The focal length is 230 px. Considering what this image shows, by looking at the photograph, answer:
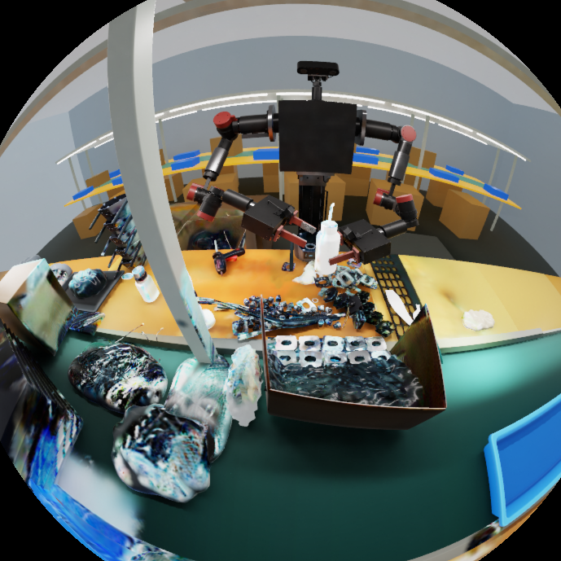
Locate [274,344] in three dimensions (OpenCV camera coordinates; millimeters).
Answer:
(-15, 156, 531)

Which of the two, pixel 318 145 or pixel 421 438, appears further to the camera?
pixel 318 145

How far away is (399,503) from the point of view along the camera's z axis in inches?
9.36

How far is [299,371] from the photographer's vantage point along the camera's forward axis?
17.04 inches

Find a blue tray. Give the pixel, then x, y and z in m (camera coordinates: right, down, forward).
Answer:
(494,447), at (0.464, 0.357, 0.224)

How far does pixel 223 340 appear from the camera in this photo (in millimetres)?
549

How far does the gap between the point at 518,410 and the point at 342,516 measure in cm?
58.1

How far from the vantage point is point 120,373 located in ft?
1.447

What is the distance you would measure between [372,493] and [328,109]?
112.2 centimetres

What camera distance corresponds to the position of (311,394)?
36.4cm

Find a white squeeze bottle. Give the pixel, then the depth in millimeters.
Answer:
(323, 247), 551 millimeters

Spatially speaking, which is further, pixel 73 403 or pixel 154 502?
pixel 73 403

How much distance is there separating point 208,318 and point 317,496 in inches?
19.77

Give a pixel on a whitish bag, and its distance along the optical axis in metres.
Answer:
(248, 385), 0.393 metres

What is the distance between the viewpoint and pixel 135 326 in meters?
0.592

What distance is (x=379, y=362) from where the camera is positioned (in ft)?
1.457

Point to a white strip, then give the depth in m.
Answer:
[402,313], 0.578 m

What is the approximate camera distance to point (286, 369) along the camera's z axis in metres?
0.447

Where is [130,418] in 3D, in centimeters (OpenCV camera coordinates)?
(-33.9, 29.9, 35.6)

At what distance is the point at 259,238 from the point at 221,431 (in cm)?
136.0

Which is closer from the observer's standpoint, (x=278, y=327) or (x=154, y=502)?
(x=154, y=502)
